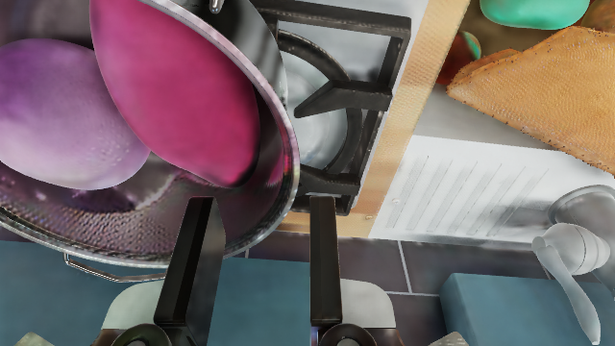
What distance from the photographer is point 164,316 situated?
0.079 meters

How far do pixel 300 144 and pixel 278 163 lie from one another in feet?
0.214

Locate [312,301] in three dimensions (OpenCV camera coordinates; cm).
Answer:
(0.1, 2.8, 8.2)

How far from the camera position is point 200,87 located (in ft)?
0.424

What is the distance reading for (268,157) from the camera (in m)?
0.180

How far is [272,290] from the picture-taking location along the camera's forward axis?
241mm

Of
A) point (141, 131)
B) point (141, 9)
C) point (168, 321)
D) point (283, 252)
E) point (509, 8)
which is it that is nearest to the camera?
point (168, 321)

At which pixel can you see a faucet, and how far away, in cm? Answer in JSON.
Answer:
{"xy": [590, 236], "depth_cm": 24.9}

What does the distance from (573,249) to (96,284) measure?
306mm

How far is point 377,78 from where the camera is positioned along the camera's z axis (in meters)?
0.200

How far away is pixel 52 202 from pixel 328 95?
13.5cm

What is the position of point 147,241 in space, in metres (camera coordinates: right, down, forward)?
(-0.076, 0.032, 0.176)

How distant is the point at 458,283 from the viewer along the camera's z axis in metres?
0.268

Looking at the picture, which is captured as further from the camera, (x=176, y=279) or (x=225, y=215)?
(x=225, y=215)

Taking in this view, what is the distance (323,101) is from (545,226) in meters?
0.249

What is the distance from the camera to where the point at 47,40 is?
0.138 metres

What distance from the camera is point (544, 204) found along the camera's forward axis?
29.7cm

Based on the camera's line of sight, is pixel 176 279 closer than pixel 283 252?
Yes
